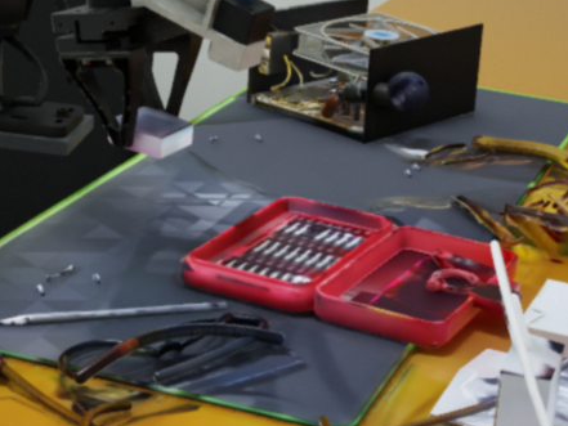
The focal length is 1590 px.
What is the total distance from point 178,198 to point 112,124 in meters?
0.156

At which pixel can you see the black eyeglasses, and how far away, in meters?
[226,330], 1.001 meters

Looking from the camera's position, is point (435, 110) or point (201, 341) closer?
point (201, 341)

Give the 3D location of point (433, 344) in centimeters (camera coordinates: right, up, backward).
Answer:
(9.8, -8.6, -103.6)

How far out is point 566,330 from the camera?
105.1cm

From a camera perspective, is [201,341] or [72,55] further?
[72,55]

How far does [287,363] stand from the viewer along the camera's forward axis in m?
1.004

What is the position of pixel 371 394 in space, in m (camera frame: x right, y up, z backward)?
(0.054, -0.111, -0.970)

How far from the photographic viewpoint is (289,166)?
137.3 cm

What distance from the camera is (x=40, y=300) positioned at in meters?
1.070

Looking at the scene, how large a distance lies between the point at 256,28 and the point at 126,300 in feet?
0.672

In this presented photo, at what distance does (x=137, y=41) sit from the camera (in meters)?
1.117

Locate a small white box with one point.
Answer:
[159,134]

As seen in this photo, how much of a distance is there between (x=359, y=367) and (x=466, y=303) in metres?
0.103

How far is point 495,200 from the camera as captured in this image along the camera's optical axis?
4.360 feet

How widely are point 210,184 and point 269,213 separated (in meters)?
0.113

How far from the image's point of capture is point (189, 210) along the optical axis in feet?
4.112

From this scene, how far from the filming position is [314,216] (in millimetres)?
1232

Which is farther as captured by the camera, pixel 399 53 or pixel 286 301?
pixel 399 53

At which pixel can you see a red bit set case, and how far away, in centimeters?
(254, 264), 112.9 centimeters
